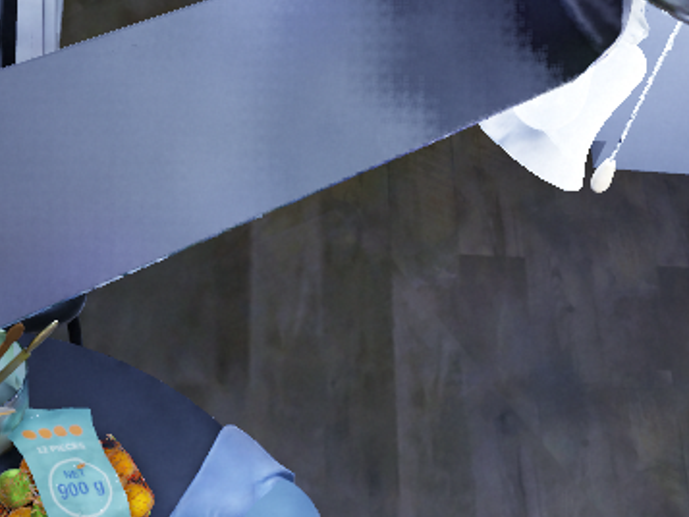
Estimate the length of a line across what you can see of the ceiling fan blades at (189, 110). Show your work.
Physical span ~ 14.0 cm
Edge pixels: (158, 15), (229, 229)
Apparent span = sqrt((229 - 158)**2 + (229 - 15)**2) = 225 px
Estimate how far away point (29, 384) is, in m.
2.32
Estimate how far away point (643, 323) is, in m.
3.48
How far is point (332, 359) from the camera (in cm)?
326.5
